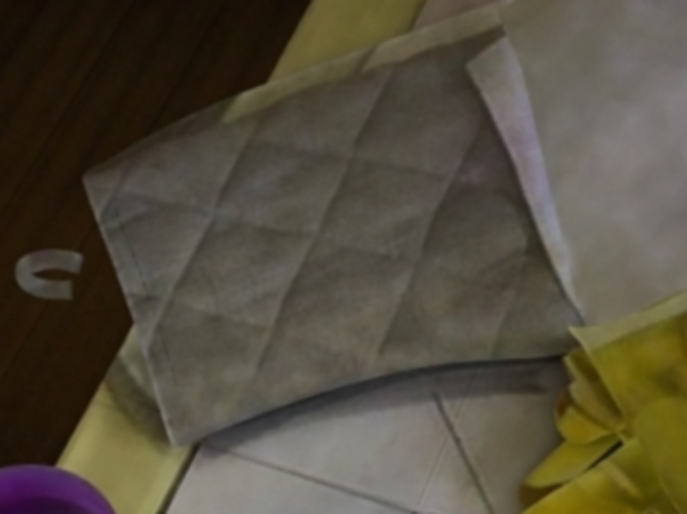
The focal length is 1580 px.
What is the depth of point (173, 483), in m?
0.716
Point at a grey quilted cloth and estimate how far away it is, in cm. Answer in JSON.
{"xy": [440, 232], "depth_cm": 73.6}
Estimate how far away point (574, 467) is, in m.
0.687
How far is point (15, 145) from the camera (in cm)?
204.6
